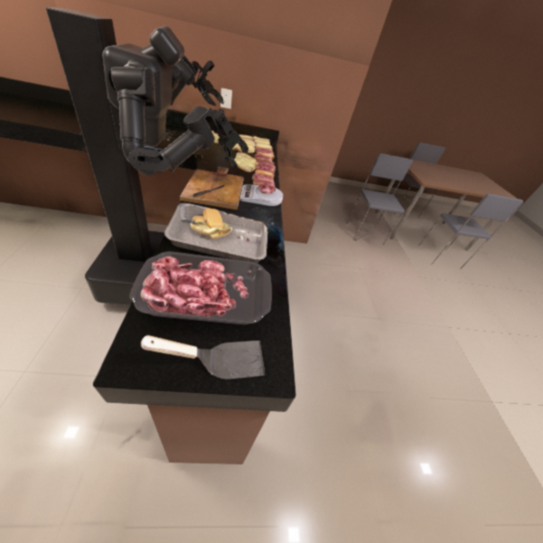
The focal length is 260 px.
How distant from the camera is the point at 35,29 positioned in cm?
160.5

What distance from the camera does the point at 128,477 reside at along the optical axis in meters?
1.276

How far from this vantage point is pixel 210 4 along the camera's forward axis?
1542 millimetres

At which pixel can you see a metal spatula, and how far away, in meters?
(251, 363), 0.752 meters

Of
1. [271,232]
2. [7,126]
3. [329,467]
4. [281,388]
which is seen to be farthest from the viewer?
[7,126]

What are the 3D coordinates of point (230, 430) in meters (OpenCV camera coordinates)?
(-0.148, 0.577, 0.972)

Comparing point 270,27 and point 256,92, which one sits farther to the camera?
point 256,92

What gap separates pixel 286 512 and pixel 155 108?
1.969 meters

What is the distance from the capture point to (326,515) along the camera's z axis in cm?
131.2

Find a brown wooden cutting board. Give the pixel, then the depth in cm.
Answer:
(226, 200), 130.7 cm

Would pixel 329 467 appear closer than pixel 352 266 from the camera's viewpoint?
Yes

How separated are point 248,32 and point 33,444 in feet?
8.504

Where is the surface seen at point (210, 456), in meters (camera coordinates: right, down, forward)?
(-0.286, 0.870, 1.260)

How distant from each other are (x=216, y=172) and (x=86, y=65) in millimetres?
705

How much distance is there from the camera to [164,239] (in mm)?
1055

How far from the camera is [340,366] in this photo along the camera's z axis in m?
1.893

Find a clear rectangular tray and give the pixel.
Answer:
(248,309)

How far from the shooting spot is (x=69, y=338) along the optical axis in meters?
1.682

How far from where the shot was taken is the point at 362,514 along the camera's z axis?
1.339m

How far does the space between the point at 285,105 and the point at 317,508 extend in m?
2.490
